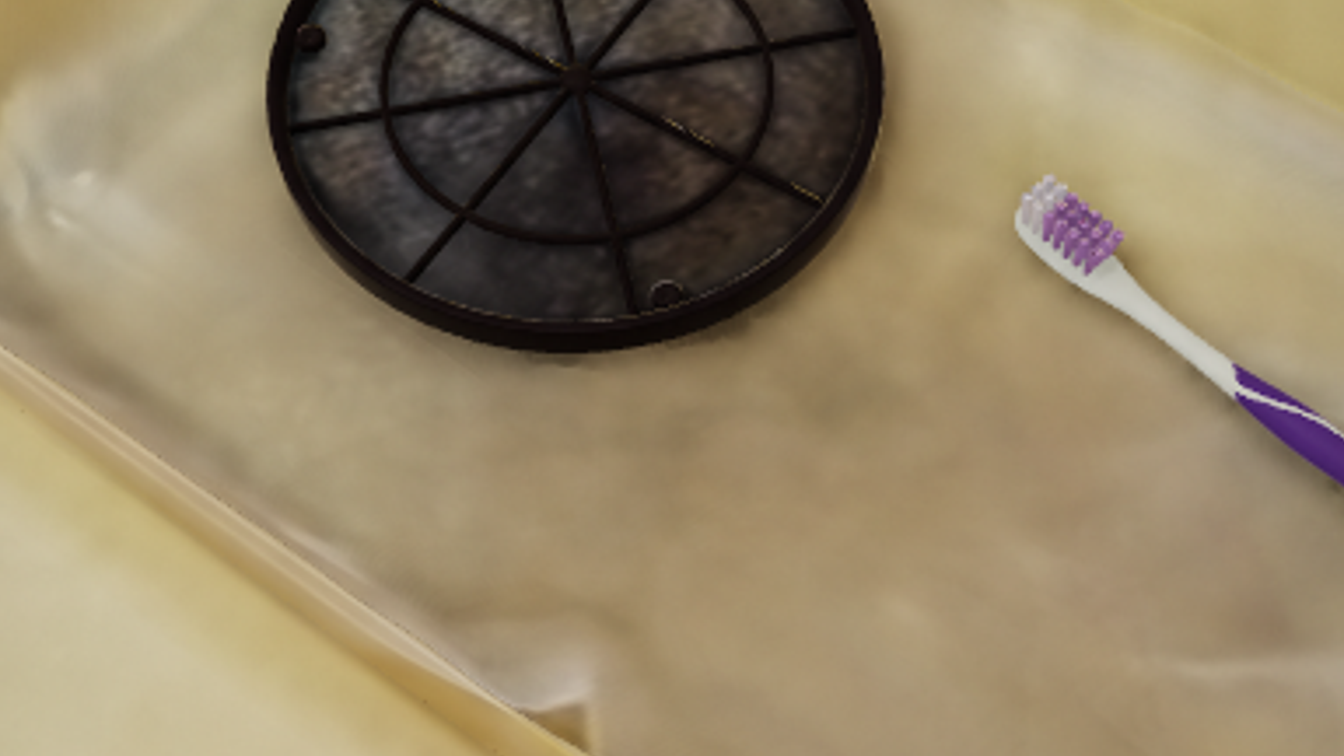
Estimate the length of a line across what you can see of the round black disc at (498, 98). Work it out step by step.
True size ≈ 17.1 cm
Edges: (266, 98), (884, 98)
Size in pixels = 884 - 266 = 618 px
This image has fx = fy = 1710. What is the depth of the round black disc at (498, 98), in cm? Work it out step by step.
Distance from the camera = focal length · true size / size in pixels = 1710 · 17.1 / 618 = 47.3 cm
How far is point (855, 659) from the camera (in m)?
0.378
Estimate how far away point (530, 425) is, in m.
0.443
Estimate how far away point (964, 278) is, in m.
0.460
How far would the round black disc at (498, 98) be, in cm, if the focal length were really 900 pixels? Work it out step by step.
Distance from the camera = focal length · true size / size in pixels = 900 · 17.1 / 618 = 24.9 cm
